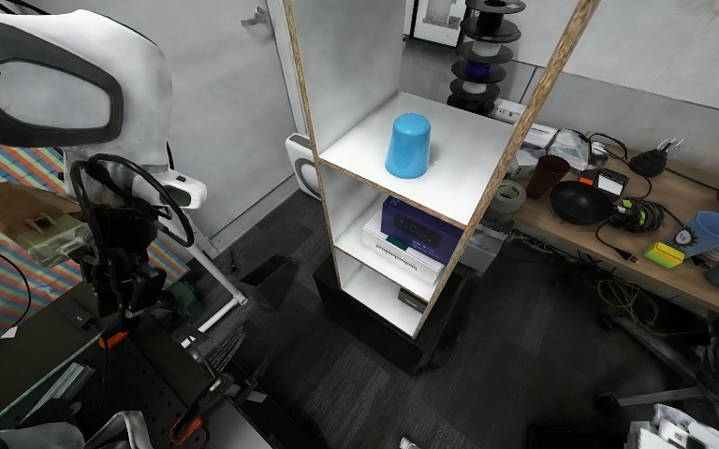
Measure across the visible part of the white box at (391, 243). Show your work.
Real size ≈ 21.6 cm
Endpoints: (368, 221), (432, 283)
Size in the image = sqrt((432 - 368)^2 + (283 - 221)^2) = 89 px
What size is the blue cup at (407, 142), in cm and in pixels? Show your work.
Real size ≈ 10.4 cm
Endpoints: (405, 179), (410, 113)
Size in the image = sqrt((410 - 405)^2 + (179 - 113)^2) = 66 px
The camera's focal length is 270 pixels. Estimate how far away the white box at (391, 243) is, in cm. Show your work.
Distance from the camera = focal length * real size / size in the image = 270 * 21.6 / 89 = 65.5 cm
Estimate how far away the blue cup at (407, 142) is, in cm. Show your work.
Distance from the camera = focal length * real size / size in the image = 270 * 10.4 / 66 = 42.5 cm
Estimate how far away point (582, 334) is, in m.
1.33
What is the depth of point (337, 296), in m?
1.03
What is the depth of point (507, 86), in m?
1.22
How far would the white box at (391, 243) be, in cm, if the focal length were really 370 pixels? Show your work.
Distance from the camera = focal length * real size / size in the image = 370 * 21.6 / 89 = 89.8 cm
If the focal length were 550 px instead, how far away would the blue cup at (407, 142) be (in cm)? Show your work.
Distance from the camera = focal length * real size / size in the image = 550 * 10.4 / 66 = 86.7 cm
